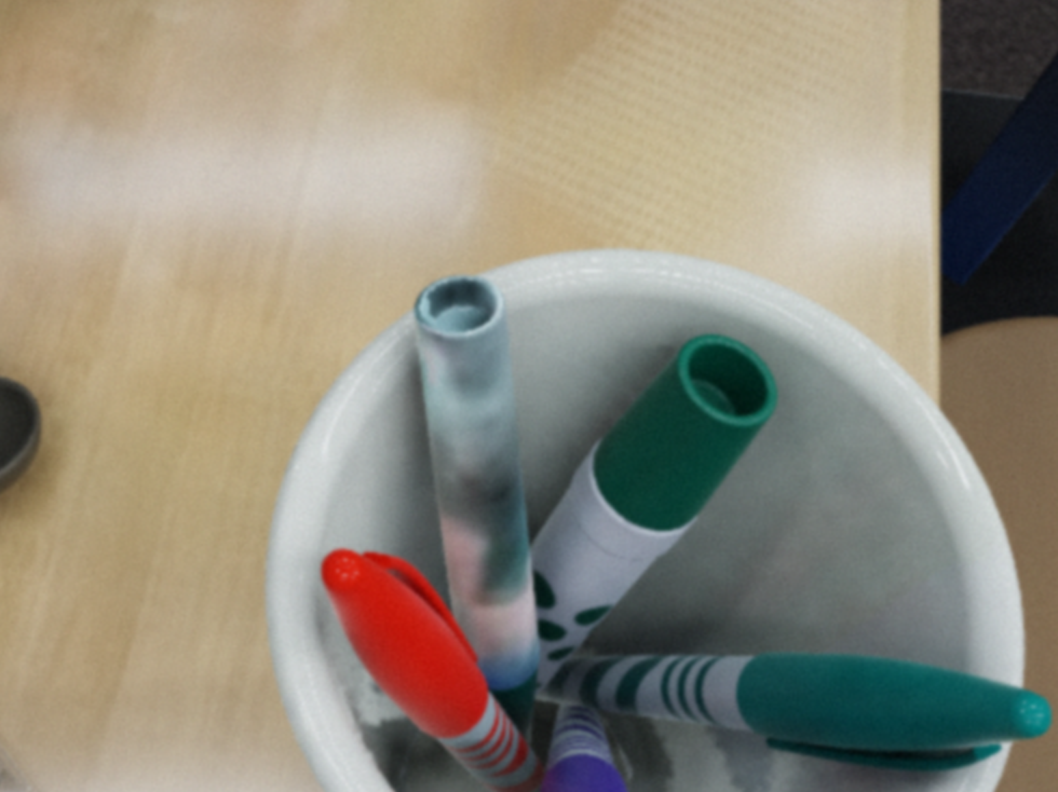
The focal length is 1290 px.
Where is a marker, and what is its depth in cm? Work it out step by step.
Position in the image: (493, 605)
Edges: (436, 486), (522, 478)
Size in pixels = √((522 - 436)² + (486 - 478)²) = 86 px
Actual size ≈ 1.2 cm
Distance from the camera = focal length · actual size / size in pixels = 1290 · 1.2 / 86 = 18.0 cm
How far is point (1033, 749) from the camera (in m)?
0.615
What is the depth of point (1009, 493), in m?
0.670
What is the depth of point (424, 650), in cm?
15.1
